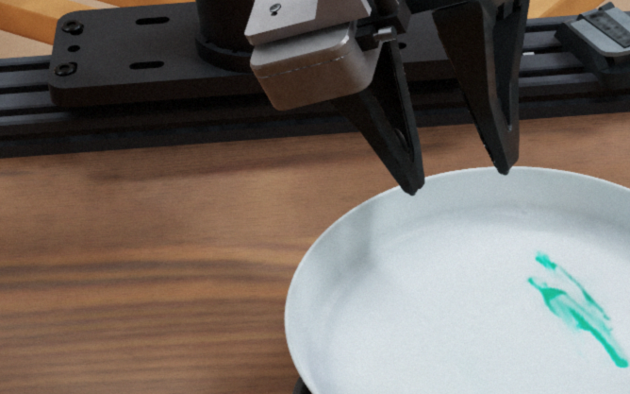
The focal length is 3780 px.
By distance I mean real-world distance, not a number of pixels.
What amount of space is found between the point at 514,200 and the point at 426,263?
49 millimetres

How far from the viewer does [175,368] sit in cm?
157.5

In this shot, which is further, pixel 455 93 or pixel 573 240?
pixel 455 93

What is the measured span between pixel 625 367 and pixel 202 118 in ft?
0.932

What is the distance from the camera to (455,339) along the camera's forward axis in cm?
153.2

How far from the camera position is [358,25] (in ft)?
4.629

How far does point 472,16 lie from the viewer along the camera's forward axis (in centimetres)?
144.7

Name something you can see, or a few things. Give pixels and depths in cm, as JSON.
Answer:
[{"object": "plate", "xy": [445, 313], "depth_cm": 154.4}]

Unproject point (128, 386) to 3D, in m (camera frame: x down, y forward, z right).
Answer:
(0.078, 1.567, -0.077)

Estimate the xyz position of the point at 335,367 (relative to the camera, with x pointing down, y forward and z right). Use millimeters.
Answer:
(68, 1522, 8)

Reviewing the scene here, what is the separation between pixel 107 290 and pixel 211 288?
46mm

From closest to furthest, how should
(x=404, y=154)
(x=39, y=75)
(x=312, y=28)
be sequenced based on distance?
(x=312, y=28), (x=404, y=154), (x=39, y=75)

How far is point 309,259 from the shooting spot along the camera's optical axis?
60.81 inches

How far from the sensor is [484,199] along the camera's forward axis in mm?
1587

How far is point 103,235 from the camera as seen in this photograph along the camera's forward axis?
1667 millimetres

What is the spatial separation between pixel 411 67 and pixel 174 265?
5.70 inches

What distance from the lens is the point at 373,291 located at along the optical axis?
155.6cm

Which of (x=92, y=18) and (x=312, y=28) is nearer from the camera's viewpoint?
(x=312, y=28)
